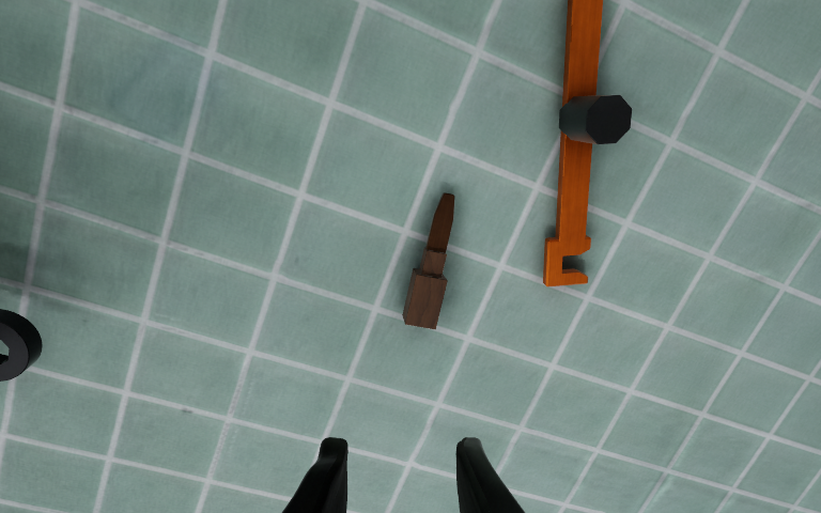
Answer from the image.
In gripper-forward terms, how far away is the dark brown peg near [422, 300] from the tips in meters?

0.08

How much lateral travel brings the tool tip in line with point [613, 266] in meters? Use signs: + is right.

0.10

Looking at this wrist-camera photo, should the end effector go up or down to be pointed right at the dark brown peg?

up

Along the direction of approach, how far does point [613, 266] lie ahead of the tips in meters?

0.10

Quick one: lateral offset from the jaws to point [561, 213] in meters? Count right as positive.

0.07

how far to point [78, 161] from gripper tips in each direction
Answer in meters. Positive means right and up and forward.

-0.13, 0.07, 0.08

How much does the wrist need to advance for the fingertips to be even with point [561, 213] in meters?

0.10

